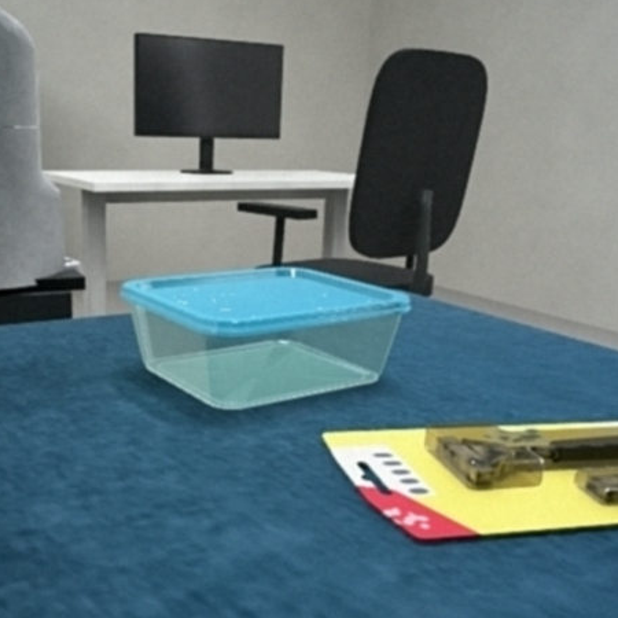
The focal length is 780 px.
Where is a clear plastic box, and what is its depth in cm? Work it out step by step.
Position in the image: (319, 360)
Edge pixels: (141, 354), (384, 365)
Apparent size = sqrt((384 - 141)^2 + (365 - 354)^2) = 243 px
Actual size: about 14.4 cm
Depth = focal length * actual size / apparent size = 780 * 14.4 / 243 = 46.2 cm
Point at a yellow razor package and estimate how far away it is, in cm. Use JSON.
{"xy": [475, 473], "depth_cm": 31.8}
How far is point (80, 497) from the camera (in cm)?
31.2
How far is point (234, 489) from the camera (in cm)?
32.3
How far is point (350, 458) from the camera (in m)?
0.351
